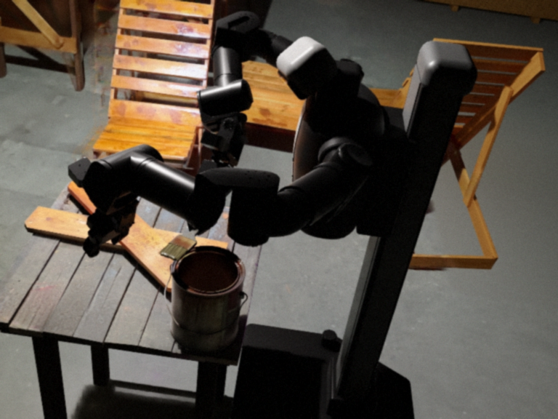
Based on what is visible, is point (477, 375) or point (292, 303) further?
point (292, 303)

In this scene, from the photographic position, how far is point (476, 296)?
3030mm

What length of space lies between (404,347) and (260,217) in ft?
6.056

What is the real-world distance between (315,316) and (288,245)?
0.495 metres

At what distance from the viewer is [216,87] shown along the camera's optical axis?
152.0 centimetres

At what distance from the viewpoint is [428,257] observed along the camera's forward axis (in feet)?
10.127

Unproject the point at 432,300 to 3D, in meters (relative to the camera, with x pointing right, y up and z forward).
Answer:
(0.729, -0.429, 2.970)

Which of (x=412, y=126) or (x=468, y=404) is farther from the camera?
(x=468, y=404)

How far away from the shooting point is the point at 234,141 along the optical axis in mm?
1522

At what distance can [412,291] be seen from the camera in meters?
3.003

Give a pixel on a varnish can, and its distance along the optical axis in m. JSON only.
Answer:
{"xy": [210, 318], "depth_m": 1.423}

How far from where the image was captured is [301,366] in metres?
2.173

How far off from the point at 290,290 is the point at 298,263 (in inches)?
7.89

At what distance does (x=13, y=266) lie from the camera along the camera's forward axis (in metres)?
1.647

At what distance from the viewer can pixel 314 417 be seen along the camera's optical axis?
197.4 centimetres

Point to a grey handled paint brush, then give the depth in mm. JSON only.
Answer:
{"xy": [173, 252], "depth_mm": 1400}

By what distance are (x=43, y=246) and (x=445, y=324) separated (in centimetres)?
184.8

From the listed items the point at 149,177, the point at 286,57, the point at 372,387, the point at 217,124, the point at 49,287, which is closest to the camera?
the point at 149,177

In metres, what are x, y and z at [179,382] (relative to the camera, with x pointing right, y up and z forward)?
(-0.382, -0.664, 2.409)
